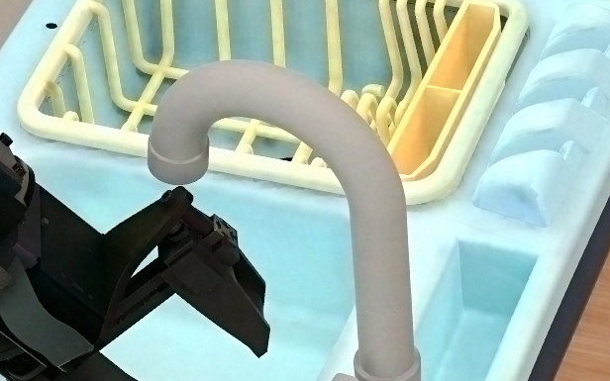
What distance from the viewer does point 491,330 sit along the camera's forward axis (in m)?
1.414

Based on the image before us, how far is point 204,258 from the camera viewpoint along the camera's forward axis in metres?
1.229

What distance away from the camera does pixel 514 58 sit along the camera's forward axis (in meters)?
1.507

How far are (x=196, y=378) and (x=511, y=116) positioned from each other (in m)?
0.162

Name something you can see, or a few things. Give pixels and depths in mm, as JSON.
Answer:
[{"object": "yellow dish rack", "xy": [451, 92], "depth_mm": 1451}]

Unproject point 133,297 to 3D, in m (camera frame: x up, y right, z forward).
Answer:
(-0.036, -0.058, 1.244)

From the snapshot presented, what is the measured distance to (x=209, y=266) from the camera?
4.029 ft

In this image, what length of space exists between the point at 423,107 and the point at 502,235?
0.269 feet

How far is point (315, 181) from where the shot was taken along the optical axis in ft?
4.654

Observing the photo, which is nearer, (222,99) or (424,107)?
(222,99)

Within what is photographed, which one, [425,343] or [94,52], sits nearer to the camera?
[425,343]

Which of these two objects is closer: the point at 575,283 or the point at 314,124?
the point at 314,124

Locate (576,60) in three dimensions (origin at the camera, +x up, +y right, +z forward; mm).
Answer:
(51, 107, 1443)

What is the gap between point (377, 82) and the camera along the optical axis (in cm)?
154.1

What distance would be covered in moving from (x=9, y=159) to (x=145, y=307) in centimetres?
8.4

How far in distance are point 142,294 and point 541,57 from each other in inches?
11.00

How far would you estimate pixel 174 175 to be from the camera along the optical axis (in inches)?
48.59

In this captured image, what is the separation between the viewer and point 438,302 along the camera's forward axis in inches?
54.55
